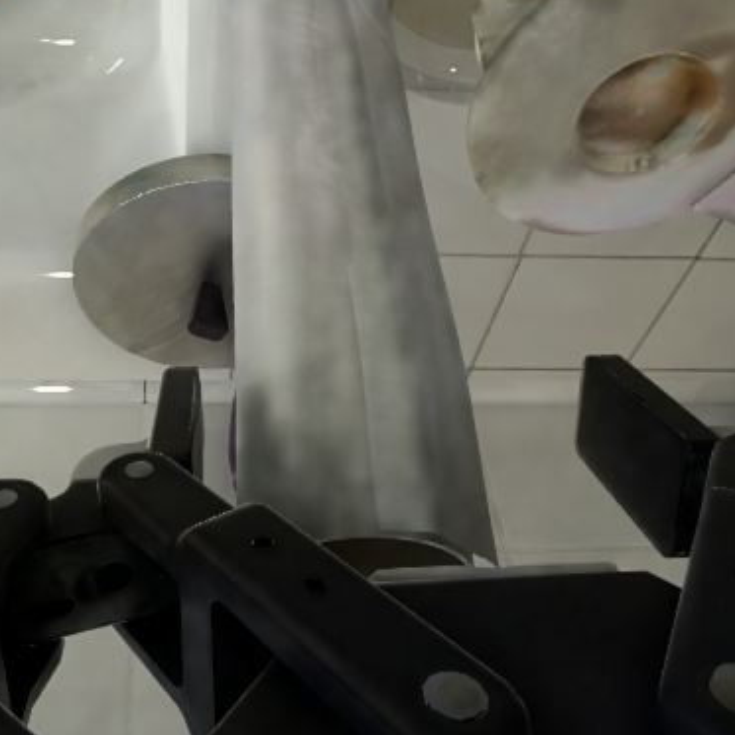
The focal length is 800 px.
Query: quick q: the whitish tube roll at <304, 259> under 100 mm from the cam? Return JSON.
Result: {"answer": false}
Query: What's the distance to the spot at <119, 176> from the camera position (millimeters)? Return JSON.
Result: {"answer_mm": 488}
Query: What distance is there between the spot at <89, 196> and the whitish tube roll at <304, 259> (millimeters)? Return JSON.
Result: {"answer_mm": 357}
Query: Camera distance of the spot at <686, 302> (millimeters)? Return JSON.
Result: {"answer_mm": 559}
